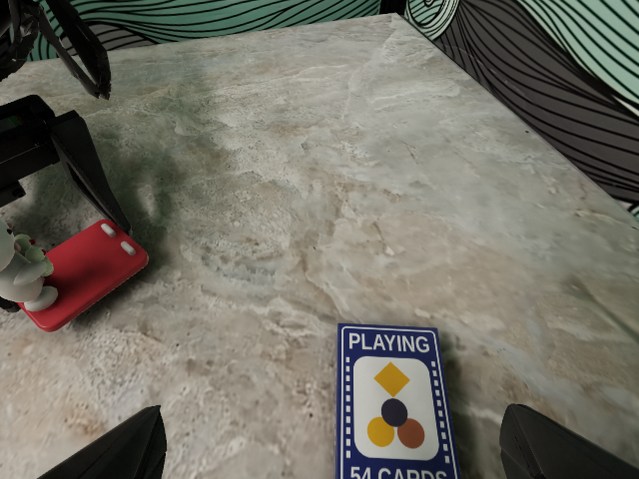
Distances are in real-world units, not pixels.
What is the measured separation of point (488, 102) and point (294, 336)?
340 mm

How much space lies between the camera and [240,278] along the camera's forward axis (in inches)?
10.37

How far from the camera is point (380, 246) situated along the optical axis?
0.932 feet

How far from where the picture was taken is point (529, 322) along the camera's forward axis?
249 millimetres

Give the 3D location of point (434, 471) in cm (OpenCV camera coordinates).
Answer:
(5.5, 11.2, 17.8)

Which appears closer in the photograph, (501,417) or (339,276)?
(501,417)

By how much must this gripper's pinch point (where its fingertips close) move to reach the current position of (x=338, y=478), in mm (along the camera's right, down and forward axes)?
(5, 69, 91)

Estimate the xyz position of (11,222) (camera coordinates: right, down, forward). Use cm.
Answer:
(-24.0, -1.4, 28.9)

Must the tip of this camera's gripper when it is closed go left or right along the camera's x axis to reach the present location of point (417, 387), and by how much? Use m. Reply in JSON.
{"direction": "right", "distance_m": 0.050}

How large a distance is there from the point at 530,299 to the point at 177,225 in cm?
26.7

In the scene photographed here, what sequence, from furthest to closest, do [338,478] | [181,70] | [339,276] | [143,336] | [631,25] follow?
[181,70] > [631,25] > [339,276] > [143,336] > [338,478]

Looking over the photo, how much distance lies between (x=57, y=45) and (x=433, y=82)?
362 millimetres

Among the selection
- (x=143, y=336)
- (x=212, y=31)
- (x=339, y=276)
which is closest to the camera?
(x=143, y=336)

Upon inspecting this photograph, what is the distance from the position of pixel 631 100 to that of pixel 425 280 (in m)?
0.25

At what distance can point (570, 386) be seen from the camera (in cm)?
22.4

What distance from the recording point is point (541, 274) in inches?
10.73

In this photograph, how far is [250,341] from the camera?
0.24 metres

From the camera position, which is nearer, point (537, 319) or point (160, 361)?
point (160, 361)

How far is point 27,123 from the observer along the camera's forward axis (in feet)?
0.76

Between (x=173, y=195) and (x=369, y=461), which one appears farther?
(x=173, y=195)

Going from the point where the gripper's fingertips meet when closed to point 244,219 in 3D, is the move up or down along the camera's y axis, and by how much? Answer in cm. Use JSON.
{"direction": "up", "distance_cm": 6.1}

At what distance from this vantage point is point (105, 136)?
0.35 metres

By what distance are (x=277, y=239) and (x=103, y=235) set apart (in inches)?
4.70

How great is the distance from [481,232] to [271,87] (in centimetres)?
27.4

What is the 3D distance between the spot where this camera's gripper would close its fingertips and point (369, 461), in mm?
117

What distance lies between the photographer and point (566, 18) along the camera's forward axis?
356 millimetres

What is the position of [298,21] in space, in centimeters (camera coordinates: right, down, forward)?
(-3.2, -33.0, 56.0)
